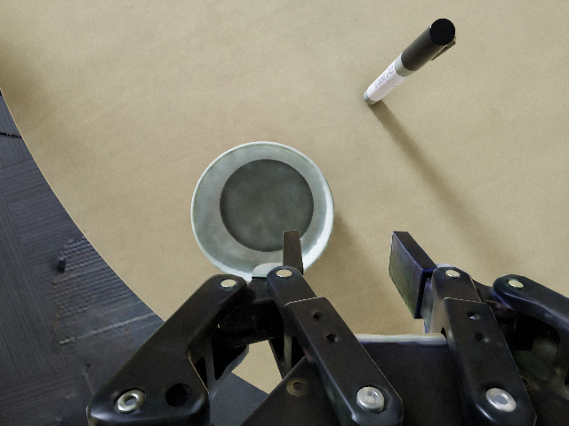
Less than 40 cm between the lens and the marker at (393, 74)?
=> Yes
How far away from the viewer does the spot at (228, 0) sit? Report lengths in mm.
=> 307 mm
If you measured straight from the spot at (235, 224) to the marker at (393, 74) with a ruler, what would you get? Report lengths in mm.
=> 174 mm
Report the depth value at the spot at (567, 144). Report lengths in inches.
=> 12.7 in
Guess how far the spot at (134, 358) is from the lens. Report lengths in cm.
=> 8.4 cm
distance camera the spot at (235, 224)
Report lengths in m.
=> 0.319 m
